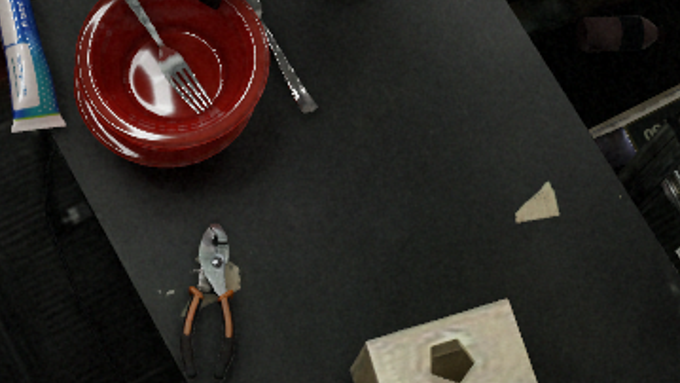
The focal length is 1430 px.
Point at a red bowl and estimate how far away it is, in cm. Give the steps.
Location: (230, 82)
Edge pixels: (75, 58), (268, 58)
Apparent size = 268 − 75 = 193 px
Real size ≈ 17.6 cm
Distance from the camera = focal length × real size / apparent size = 1430 × 17.6 / 193 = 130.4 cm
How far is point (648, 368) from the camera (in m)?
1.464
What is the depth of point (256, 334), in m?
1.392
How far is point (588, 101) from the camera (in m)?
2.359
